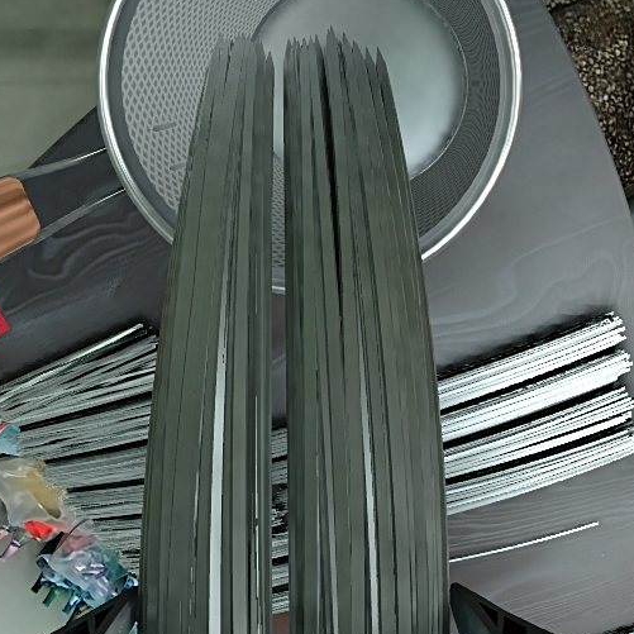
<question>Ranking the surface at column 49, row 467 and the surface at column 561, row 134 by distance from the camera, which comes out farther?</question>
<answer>The surface at column 49, row 467</answer>
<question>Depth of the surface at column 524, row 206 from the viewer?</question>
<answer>About 30.6 cm</answer>
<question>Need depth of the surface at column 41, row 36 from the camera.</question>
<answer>About 19.5 cm</answer>
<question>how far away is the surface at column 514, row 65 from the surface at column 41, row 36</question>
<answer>About 22.3 cm</answer>
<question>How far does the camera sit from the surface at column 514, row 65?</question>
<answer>About 13.2 cm</answer>
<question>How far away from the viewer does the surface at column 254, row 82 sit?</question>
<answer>About 15.0 cm</answer>
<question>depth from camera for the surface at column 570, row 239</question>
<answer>About 30.8 cm</answer>
